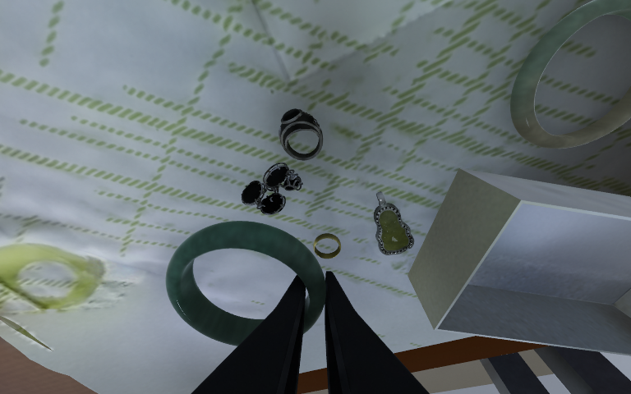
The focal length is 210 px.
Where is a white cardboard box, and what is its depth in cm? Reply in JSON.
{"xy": [492, 256], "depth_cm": 16.7}
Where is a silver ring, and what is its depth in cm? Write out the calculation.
Pixel: (290, 125)
Edges: (300, 109), (300, 160)
Size in the image = 160 - 109 = 51 px
Physical size ≈ 2.9 cm
Distance from the camera = focal length · physical size / size in the image = 210 · 2.9 / 51 = 11.9 cm
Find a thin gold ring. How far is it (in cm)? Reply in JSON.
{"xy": [325, 256], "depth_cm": 16.8}
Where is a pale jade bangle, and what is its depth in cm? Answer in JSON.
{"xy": [587, 11], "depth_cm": 9.7}
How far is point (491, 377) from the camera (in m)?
0.374
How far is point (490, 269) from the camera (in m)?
0.172
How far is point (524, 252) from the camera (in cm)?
16.4
